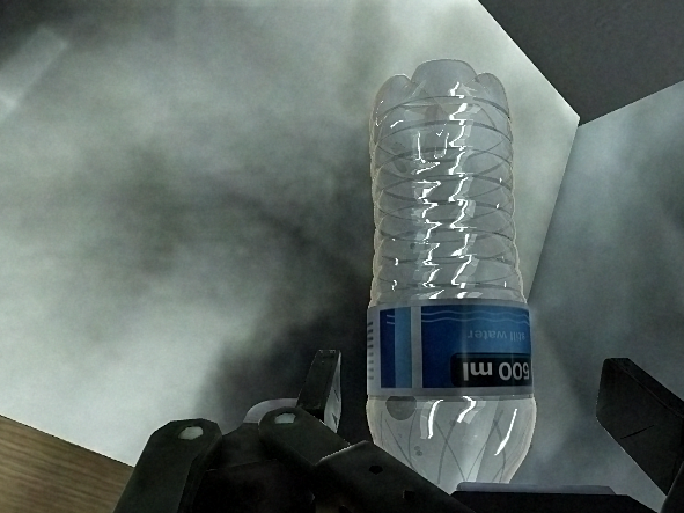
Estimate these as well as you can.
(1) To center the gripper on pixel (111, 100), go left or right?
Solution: left
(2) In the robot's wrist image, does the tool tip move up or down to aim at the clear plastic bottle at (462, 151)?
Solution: up
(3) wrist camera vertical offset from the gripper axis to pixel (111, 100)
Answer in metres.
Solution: 0.085 m up
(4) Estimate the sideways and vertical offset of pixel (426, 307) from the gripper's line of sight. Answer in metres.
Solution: 0.012 m left / 0.015 m up
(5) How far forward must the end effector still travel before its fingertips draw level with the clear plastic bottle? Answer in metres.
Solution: about 0.042 m
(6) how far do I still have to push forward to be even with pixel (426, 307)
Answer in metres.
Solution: about 0.014 m
